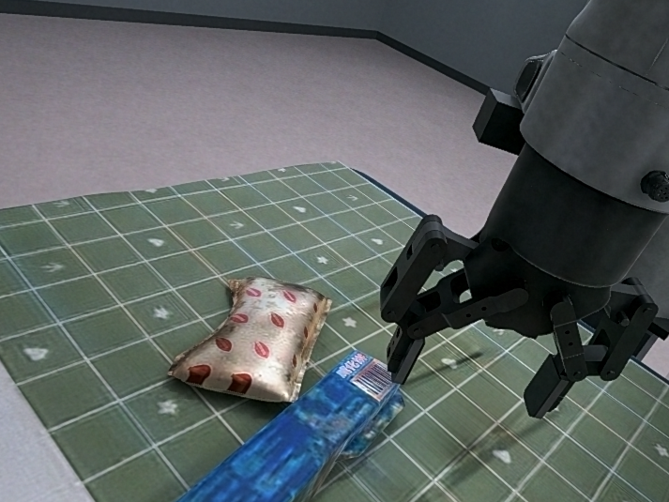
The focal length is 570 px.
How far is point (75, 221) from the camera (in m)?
0.577
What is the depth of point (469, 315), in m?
0.302
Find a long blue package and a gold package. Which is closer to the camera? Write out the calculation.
Long blue package: at (260, 489), depth: about 35.1 cm
Gold package: at (262, 327), depth: about 49.0 cm
Depths: 35.1 < 49.0
Closer: long blue package
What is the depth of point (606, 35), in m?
0.223
